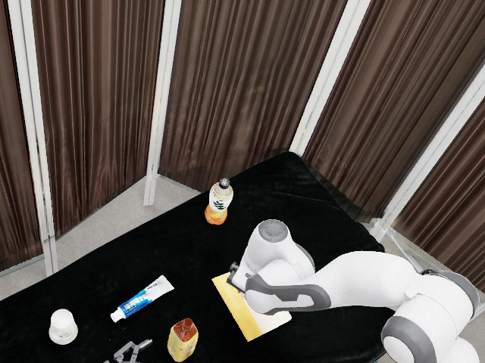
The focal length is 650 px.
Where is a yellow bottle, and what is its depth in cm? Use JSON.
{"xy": [176, 340], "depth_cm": 164.8}
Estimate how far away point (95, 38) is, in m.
1.78
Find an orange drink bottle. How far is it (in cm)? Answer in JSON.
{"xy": [214, 208], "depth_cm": 194.3}
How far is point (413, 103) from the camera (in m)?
2.08
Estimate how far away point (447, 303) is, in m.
1.19
